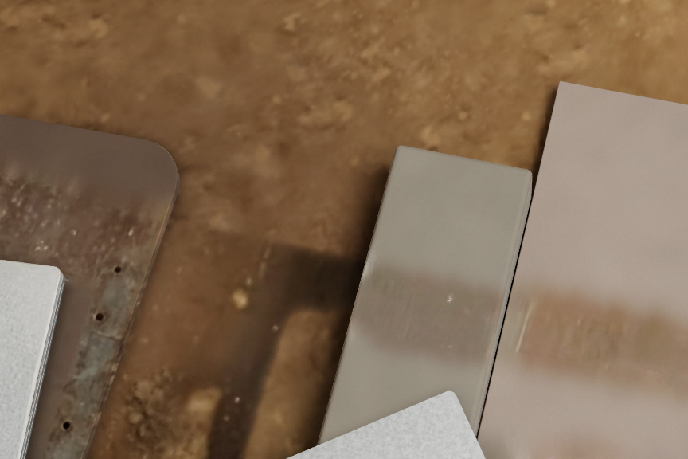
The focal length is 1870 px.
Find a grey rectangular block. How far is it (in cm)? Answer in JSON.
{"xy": [440, 201], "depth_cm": 152.2}
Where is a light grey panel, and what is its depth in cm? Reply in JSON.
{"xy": [46, 348], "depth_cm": 151.2}
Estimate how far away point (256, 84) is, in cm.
163.1
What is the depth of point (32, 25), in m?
1.665
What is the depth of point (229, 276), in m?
1.557
